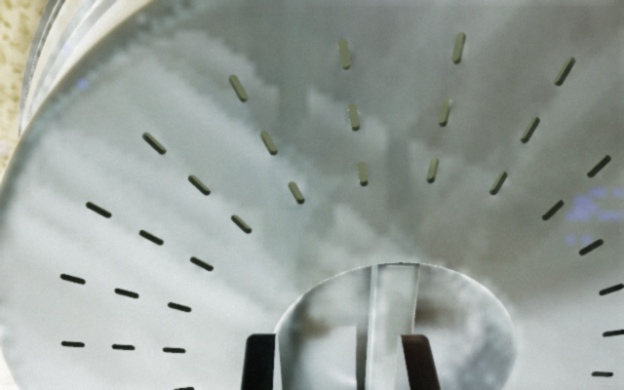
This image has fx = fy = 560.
### Give me the range from the camera to the point at [331, 288]. Report lengths in centimetres. Roughly is fine. Digits only.
16

### How far into the scene is the point at [294, 203], counting from the camera in centimetres? Roughly is fine. Digits only.
12

### Answer this for the image: the point at [131, 57] closer to the camera than the point at [542, 279]?
yep

### From this vantage point, how far off is the point at [216, 148] in centimetres? Roughly is fine. Digits only.
12

### Calculate the distance from the point at [131, 57] to the point at [608, 119]. Report lengths in centimetres. Roughly is fine. Digits only.
10

### Distance of the point at [608, 119] from the lens in centimetres? Roughly is fine. Digits only.
11

### depth from camera for the point at [411, 32]
Report lengths in centimetres. Roughly is fine. Digits only.
11

